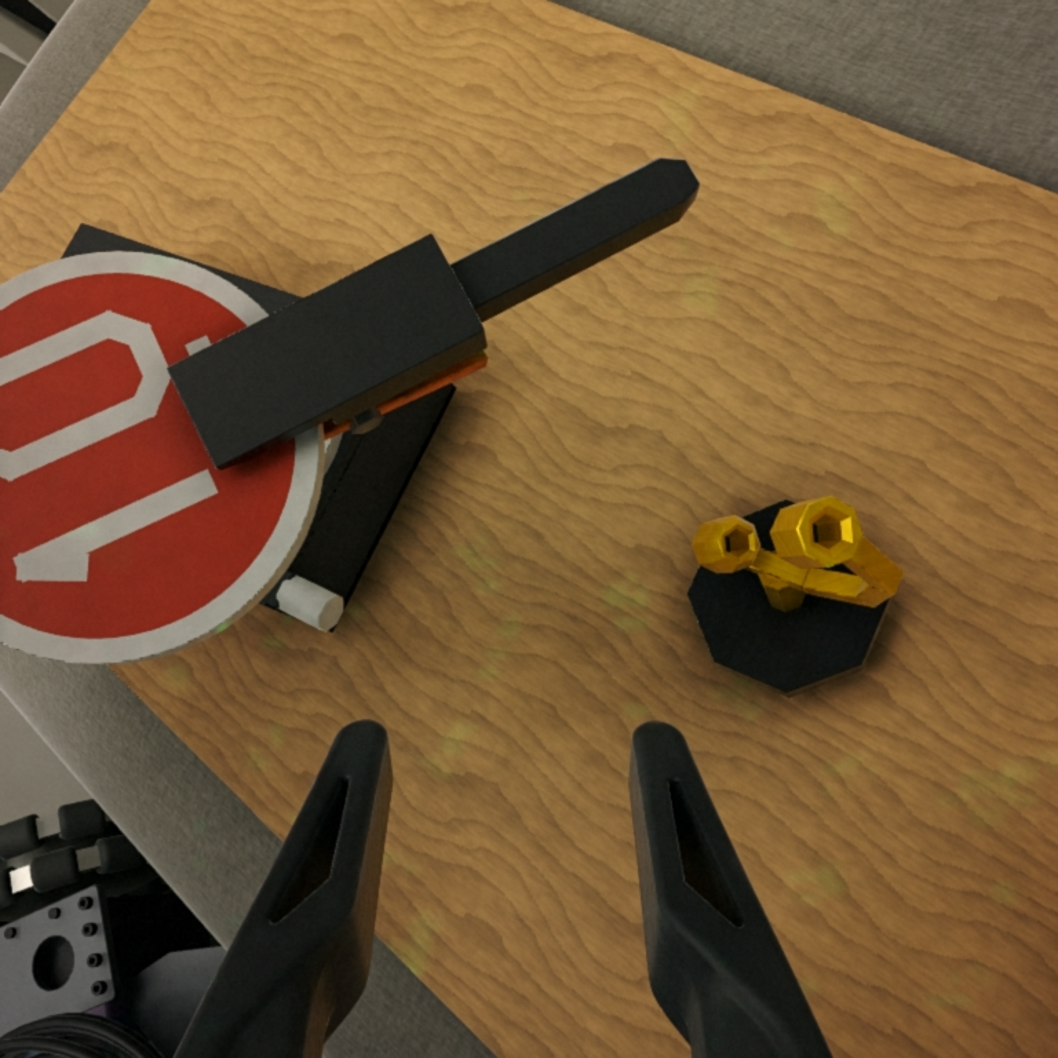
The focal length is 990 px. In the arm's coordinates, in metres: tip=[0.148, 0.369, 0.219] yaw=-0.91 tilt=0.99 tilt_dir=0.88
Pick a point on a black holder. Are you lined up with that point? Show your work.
Black holder: pixel (419, 338)
Where the gripper would land if it went straight down: (722, 797)
Error right in the image ≈ -0.021 m
Error up in the image ≈ 0.058 m
Image right, in the arm's axes = (cos(yaw), sin(yaw)) = (cos(-0.91), sin(-0.91)) = (0.614, -0.790)
Image up, in the arm's axes = (-sin(yaw), cos(yaw)) = (0.790, 0.614)
Move = error right * image right + error up * image up = -0.021 * (0.614, -0.790) + 0.058 * (0.790, 0.614) = (0.033, 0.052) m
Goal = tip + move = (0.148, 0.369) + (0.033, 0.052) = (0.181, 0.421) m
Distance to move = sqrt(0.033^2 + 0.052^2) = 0.062 m
Lined up (within 0.02 m)? 0.062 >= 0.02, so no
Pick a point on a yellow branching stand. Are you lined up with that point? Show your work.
Yellow branching stand: pixel (827, 595)
Where the gripper would land if it went straight down: (722, 797)
Error right in the image ≈ 0.031 m
Error up in the image ≈ 0.041 m
Image right, in the arm's axes = (cos(yaw), sin(yaw)) = (cos(-0.91), sin(-0.91)) = (0.614, -0.790)
Image up, in the arm's axes = (-sin(yaw), cos(yaw)) = (0.790, 0.614)
Move = error right * image right + error up * image up = 0.031 * (0.614, -0.790) + 0.041 * (0.790, 0.614) = (0.051, 0.001) m
Goal = tip + move = (0.148, 0.369) + (0.051, 0.001) = (0.199, 0.370) m
Distance to move = sqrt(0.051^2 + 0.001^2) = 0.051 m
Lined up (within 0.02 m)? 0.051 >= 0.02, so no
